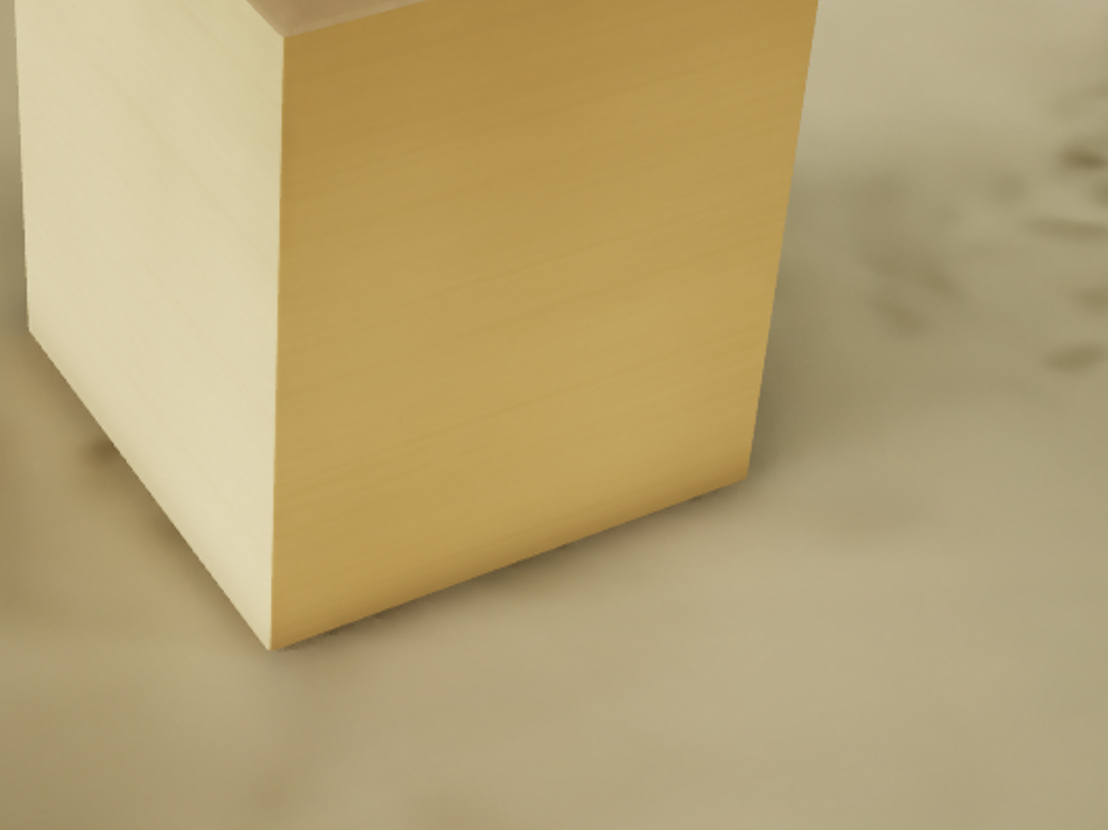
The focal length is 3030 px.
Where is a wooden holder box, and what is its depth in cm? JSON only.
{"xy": [570, 330], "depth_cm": 40.6}
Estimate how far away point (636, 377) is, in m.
0.419
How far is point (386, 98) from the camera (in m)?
0.364
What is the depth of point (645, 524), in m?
0.437
